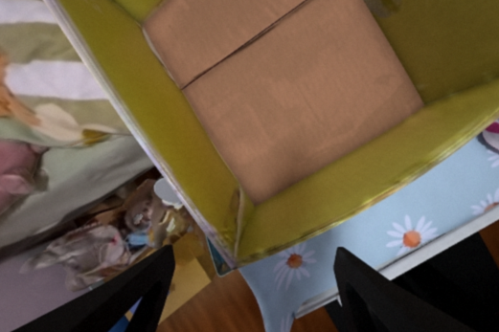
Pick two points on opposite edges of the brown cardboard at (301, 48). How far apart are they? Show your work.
True size: about 23.1 cm
Edge pixels: (195, 112), (368, 8)
Size in pixels = sqrt((368 - 195)^2 + (112 - 8)^2) = 202 px
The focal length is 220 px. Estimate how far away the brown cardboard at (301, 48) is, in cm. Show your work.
Depth = focal length * true size / size in pixels = 220 * 23.1 / 202 = 25.2 cm
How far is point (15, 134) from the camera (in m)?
0.447
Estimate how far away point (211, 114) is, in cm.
26.4
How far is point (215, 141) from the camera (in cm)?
26.6
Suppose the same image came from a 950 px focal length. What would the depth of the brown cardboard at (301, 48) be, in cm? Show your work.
Depth = focal length * true size / size in pixels = 950 * 23.1 / 202 = 108.6 cm
